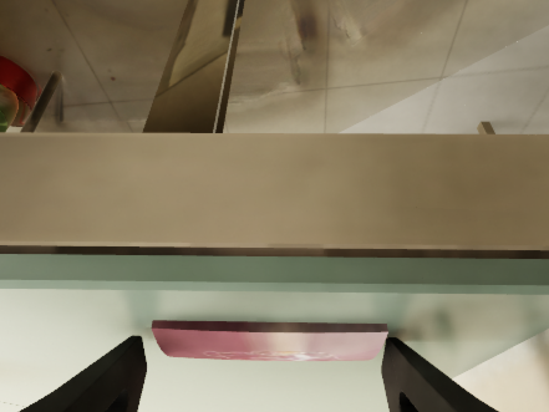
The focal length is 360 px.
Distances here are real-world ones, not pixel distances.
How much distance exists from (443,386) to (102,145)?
109 millimetres

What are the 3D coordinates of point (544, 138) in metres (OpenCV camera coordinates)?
(0.080, -0.020, 0.109)

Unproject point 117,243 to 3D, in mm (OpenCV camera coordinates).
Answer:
(-39, 9, 88)

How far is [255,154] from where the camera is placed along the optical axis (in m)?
0.105

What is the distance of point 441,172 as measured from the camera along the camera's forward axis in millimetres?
101

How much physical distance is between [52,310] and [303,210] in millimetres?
70

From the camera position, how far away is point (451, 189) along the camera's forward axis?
0.097m

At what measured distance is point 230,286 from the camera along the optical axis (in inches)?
3.14

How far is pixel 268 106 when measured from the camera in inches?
41.45

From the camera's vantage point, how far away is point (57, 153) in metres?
0.105

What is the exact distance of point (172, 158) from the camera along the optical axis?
0.340 ft

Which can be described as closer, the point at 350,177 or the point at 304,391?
the point at 350,177

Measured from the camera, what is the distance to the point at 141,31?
873 mm

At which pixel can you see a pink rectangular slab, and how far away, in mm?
(218, 335), 97 mm

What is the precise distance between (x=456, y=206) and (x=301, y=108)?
3.302 feet

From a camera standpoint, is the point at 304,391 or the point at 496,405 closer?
the point at 496,405

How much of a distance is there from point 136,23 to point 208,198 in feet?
3.037
